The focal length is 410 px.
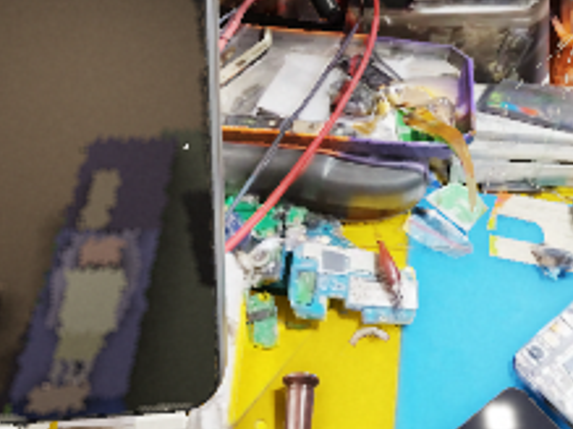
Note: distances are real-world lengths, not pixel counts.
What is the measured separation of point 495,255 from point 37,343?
0.21m

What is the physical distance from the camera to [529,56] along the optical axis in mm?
274

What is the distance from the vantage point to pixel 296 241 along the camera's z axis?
0.23m

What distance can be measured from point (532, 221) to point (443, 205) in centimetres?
5.4

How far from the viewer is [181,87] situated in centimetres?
10.5

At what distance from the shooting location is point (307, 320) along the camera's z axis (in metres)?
0.21

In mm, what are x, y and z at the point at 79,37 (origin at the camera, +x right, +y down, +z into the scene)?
(-46, -41, 103)

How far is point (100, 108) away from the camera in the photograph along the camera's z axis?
10.8cm

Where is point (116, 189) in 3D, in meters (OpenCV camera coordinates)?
(-0.042, -0.006, 0.114)

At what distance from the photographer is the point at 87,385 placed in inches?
5.23

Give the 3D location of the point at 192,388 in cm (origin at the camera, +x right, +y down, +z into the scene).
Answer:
(-2.6, 5.4, 13.2)

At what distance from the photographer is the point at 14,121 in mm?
110

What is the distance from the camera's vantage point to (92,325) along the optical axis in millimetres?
126

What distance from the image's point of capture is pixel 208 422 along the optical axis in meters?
0.18

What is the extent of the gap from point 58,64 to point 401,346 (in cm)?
17.5
